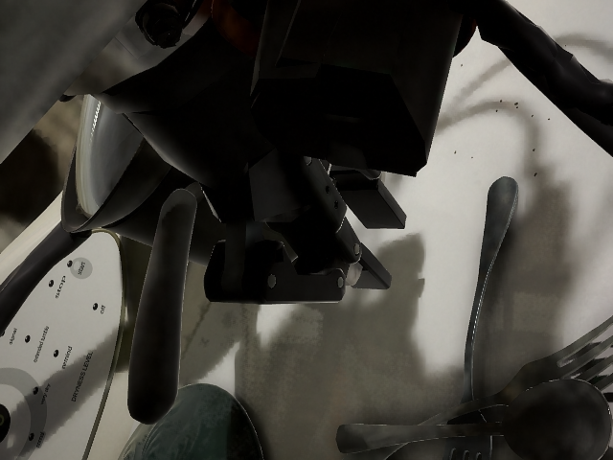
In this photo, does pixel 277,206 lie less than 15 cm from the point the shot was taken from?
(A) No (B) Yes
(A)

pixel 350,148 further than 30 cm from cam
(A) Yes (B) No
(B)

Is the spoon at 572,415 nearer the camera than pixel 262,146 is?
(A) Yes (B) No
(B)

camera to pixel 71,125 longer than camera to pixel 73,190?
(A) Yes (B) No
(A)

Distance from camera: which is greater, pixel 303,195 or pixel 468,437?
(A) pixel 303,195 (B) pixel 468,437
(B)

